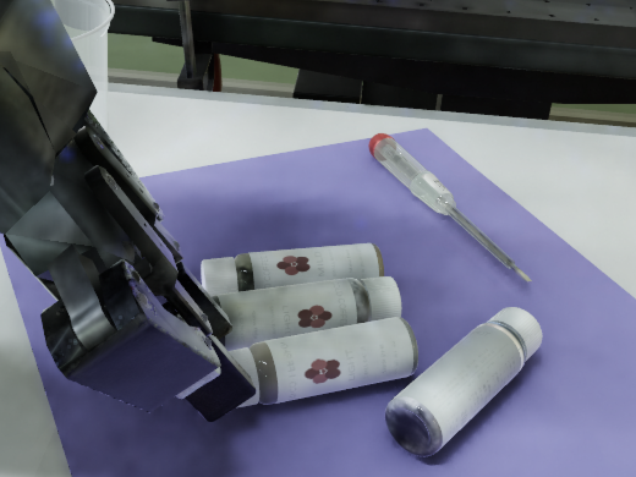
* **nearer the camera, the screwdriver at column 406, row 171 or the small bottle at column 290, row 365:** small bottle
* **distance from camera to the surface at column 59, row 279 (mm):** 229
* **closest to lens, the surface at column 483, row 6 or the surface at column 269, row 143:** surface at column 269, row 143
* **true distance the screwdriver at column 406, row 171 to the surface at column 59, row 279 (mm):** 273
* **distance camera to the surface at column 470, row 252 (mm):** 434
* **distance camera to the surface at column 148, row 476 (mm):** 308
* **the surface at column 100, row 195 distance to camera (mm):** 252
